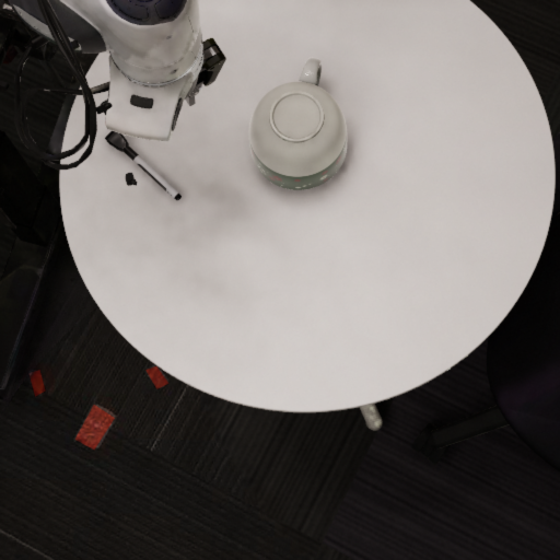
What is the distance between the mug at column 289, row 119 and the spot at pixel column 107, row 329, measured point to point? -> 2.9 ft
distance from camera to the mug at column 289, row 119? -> 4.5 ft
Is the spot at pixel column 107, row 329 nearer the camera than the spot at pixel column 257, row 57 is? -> no
